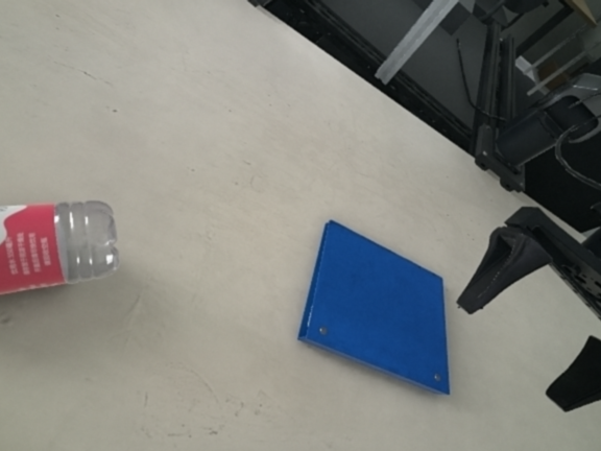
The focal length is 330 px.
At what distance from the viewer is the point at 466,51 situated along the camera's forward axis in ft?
3.114

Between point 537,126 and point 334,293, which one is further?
point 537,126

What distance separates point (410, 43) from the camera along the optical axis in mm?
600

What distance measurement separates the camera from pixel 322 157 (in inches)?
18.34

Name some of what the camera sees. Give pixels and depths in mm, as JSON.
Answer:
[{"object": "blue binder", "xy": [351, 312], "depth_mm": 355}]

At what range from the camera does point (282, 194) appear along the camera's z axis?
404 millimetres

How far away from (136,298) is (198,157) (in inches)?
6.63

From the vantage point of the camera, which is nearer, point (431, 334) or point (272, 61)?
point (431, 334)

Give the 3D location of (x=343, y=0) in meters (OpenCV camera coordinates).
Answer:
(0.097, -0.503, 0.730)

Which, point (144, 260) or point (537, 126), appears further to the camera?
point (537, 126)

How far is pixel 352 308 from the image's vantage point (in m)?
0.359

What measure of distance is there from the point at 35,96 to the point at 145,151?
0.354 feet

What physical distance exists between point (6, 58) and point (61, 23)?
0.257 feet

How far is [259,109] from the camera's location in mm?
447

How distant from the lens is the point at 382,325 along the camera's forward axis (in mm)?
368

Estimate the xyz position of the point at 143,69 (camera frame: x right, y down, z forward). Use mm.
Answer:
(-186, -185, 387)

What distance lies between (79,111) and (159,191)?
11.3 cm

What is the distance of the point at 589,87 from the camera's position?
52.2cm
